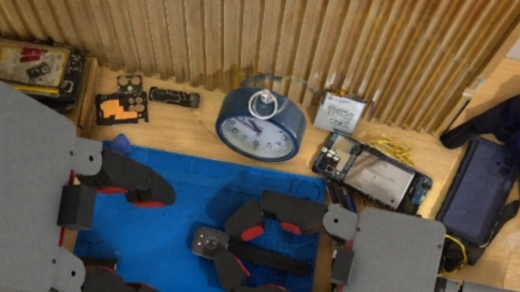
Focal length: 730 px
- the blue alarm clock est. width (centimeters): 11.4
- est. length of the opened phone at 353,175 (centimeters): 16.4
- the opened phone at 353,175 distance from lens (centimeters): 104.4
